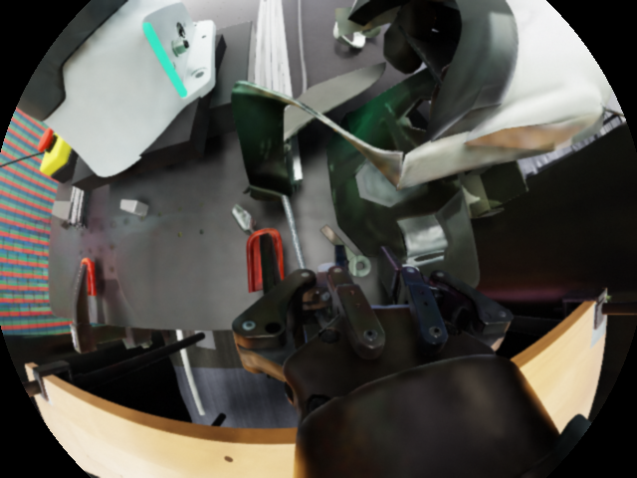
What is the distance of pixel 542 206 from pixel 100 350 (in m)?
1.253

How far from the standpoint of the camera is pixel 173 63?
118mm

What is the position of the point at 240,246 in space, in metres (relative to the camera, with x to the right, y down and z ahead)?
(-0.067, 0.006, 0.188)

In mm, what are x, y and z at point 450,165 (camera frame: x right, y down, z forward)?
(70, -39, 102)

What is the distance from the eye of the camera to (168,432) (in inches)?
5.31

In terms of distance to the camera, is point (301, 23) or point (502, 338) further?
point (301, 23)

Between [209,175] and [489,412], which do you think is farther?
[209,175]

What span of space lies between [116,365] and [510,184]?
88.5 centimetres

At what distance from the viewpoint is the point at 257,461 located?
0.439 feet

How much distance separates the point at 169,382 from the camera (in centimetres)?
68.9

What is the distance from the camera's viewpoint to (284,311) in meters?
0.092

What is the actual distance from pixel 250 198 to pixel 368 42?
0.294 metres

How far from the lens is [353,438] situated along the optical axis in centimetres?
3.2

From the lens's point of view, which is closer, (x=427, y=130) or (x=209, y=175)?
(x=427, y=130)

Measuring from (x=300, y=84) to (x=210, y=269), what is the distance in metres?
0.224

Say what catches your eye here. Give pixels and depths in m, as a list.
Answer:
- spanner (333, 239): 0.187 m

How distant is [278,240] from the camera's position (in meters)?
0.165

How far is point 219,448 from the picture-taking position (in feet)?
0.443
